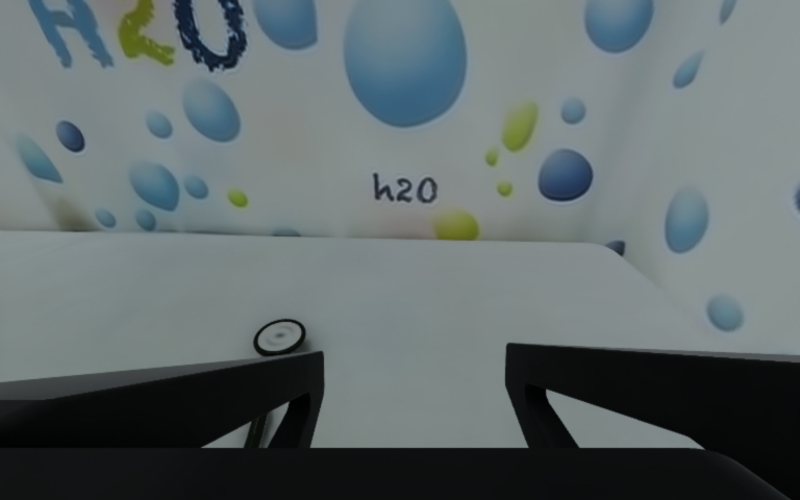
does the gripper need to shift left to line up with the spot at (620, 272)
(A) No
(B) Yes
(A)
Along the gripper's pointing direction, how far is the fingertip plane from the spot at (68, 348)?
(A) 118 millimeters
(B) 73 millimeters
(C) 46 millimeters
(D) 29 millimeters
(A)
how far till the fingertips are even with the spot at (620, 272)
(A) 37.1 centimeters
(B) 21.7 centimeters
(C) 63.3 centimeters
(B)
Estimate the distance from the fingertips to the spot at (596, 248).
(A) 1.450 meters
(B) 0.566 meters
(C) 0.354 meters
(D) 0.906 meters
(C)
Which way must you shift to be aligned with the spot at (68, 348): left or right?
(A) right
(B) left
(B)
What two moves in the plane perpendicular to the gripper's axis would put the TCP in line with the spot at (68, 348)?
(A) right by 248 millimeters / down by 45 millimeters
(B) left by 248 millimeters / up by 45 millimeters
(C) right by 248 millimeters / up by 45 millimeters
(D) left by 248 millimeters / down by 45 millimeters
(D)
